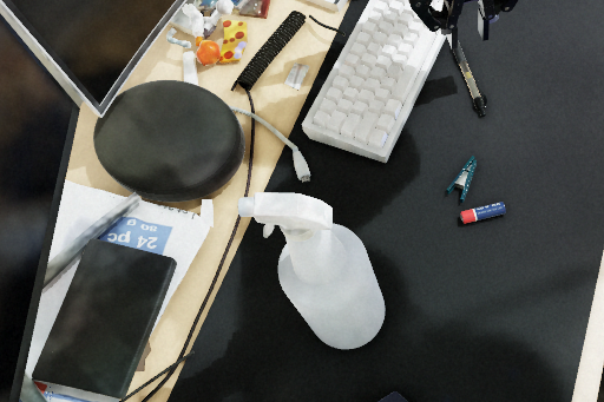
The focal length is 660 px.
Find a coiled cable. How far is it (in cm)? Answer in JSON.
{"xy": [297, 21], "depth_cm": 95.4}
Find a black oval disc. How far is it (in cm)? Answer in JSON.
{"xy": [175, 125], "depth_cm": 85.5}
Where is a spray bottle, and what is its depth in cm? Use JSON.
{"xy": [352, 308], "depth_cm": 61.2}
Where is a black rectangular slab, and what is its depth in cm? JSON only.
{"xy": [104, 279], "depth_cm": 77.4}
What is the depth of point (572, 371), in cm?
66.8
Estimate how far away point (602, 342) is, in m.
0.68
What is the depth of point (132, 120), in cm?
87.1
